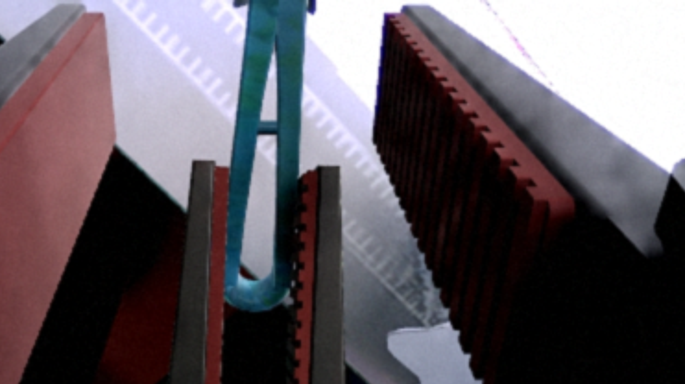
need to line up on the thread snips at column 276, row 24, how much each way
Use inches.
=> 0.3 to the right and 0.0 up
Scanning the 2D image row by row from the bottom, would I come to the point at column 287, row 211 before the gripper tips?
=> yes
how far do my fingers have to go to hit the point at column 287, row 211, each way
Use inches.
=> 0.4 to the right, 1.6 down and 1.3 forward
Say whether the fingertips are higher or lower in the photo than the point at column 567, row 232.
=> higher
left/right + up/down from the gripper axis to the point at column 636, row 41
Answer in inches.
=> 5.2 to the right and 1.0 down
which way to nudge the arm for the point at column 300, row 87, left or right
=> right
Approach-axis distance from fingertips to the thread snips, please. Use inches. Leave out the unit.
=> 1.4
